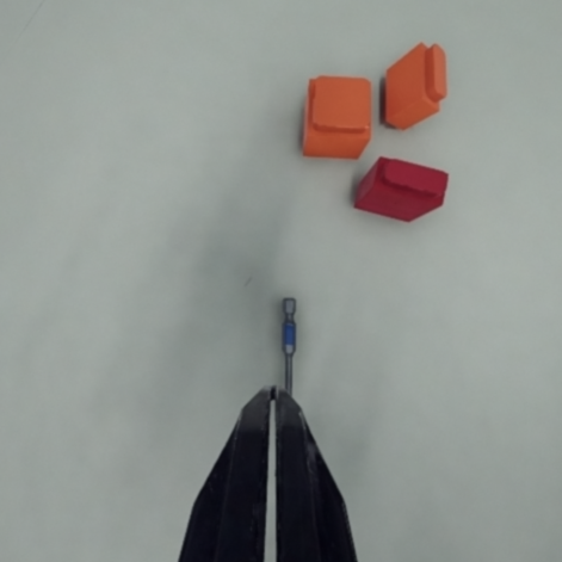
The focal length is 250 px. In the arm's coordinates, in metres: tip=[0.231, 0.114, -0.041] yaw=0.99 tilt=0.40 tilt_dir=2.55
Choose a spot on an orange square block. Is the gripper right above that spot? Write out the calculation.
Orange square block: pixel (326, 105)
Spot straight below the gripper: (273, 365)
Error right in the picture ≈ 0.024 m
Error up in the picture ≈ 0.124 m
Picture right, in the arm's axes = (cos(yaw), sin(yaw)) = (cos(0.99), sin(0.99)) = (0.549, 0.836)
Picture up, in the arm's axes = (-sin(yaw), cos(yaw)) = (-0.836, 0.549)
Move = error right × picture right + error up × picture up = 0.024 × (0.549, 0.836) + 0.124 × (-0.836, 0.549) = (-0.090, 0.088) m
Goal = tip + move = (0.231, 0.114) + (-0.090, 0.088) = (0.141, 0.202) m
Length of the move = √((-0.090)² + 0.088²) = 0.126 m
Lined up (within 0.02 m)? 0.126 ≥ 0.02, so no
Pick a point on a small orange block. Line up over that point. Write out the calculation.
Small orange block: pixel (420, 67)
Spot straight below the gripper: (273, 365)
Error right in the picture ≈ 0.070 m
Error up in the picture ≈ 0.145 m
Picture right, in the arm's axes = (cos(yaw), sin(yaw)) = (cos(0.99), sin(0.99)) = (0.549, 0.836)
Picture up, in the arm's axes = (-sin(yaw), cos(yaw)) = (-0.836, 0.549)
Move = error right × picture right + error up × picture up = 0.070 × (0.549, 0.836) + 0.145 × (-0.836, 0.549) = (-0.083, 0.138) m
Goal = tip + move = (0.231, 0.114) + (-0.083, 0.138) = (0.148, 0.252) m
Length of the move = √((-0.083)² + 0.138²) = 0.161 m
Lined up before moving (within 0.02 m)? 0.161 ≥ 0.02, so no
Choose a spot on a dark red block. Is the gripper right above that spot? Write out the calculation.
Dark red block: pixel (394, 186)
Spot straight below the gripper: (273, 365)
Error right in the picture ≈ 0.051 m
Error up in the picture ≈ 0.083 m
Picture right, in the arm's axes = (cos(yaw), sin(yaw)) = (cos(0.99), sin(0.99)) = (0.549, 0.836)
Picture up, in the arm's axes = (-sin(yaw), cos(yaw)) = (-0.836, 0.549)
Move = error right × picture right + error up × picture up = 0.051 × (0.549, 0.836) + 0.083 × (-0.836, 0.549) = (-0.041, 0.088) m
Goal = tip + move = (0.231, 0.114) + (-0.041, 0.088) = (0.190, 0.202) m
Length of the move = √((-0.041)² + 0.088²) = 0.097 m
Lined up (within 0.02 m)? 0.097 ≥ 0.02, so no
